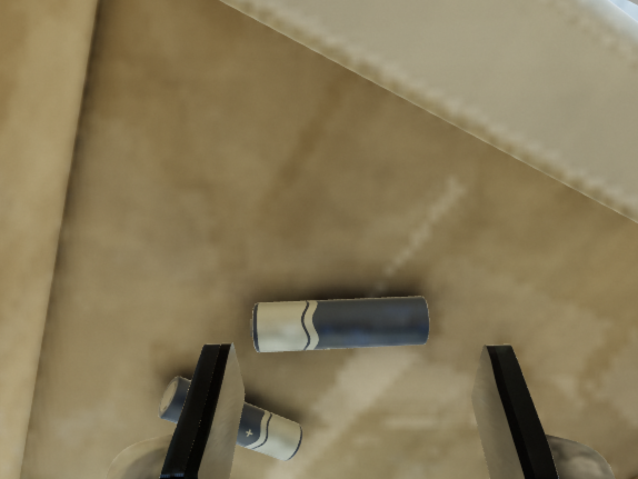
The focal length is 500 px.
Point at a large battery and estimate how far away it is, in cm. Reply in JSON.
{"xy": [320, 322], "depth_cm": 13.5}
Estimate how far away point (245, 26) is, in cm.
9.5
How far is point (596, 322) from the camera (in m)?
0.16
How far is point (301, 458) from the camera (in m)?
0.20
